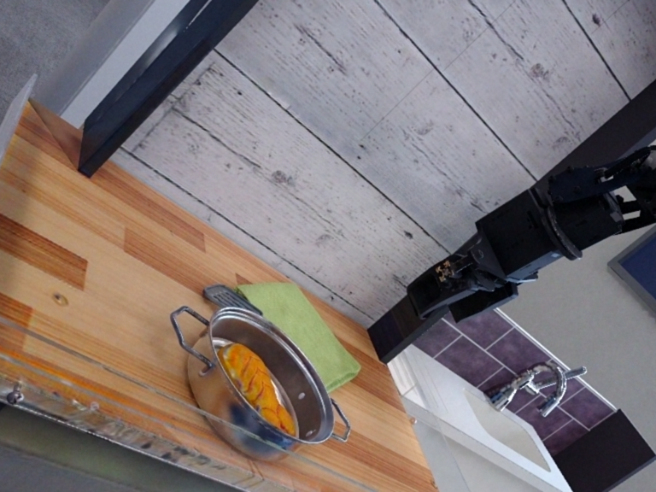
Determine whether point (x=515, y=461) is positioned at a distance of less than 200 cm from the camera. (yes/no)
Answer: yes
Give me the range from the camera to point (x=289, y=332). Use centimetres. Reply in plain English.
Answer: That's 50 cm.
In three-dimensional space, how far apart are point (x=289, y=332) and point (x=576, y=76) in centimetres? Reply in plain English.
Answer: About 33 cm apart.
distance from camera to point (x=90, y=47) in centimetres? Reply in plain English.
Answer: About 117 cm from the camera.
